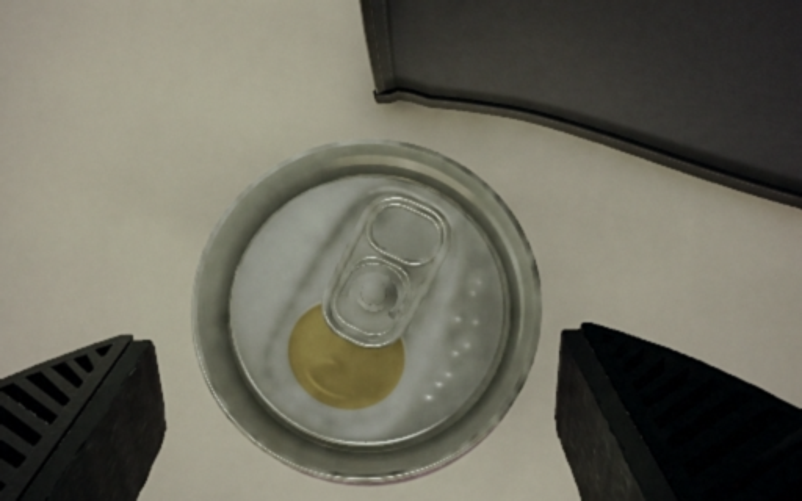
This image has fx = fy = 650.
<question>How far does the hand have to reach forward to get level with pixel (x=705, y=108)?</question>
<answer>11.7 cm.</answer>
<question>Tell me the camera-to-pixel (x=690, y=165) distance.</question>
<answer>26.2 cm.</answer>
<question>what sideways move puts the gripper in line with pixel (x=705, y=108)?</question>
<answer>11.5 cm right.</answer>
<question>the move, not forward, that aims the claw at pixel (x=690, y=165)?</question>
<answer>12.7 cm right, 0.6 cm up.</answer>
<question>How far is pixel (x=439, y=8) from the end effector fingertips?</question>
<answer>12.7 cm.</answer>
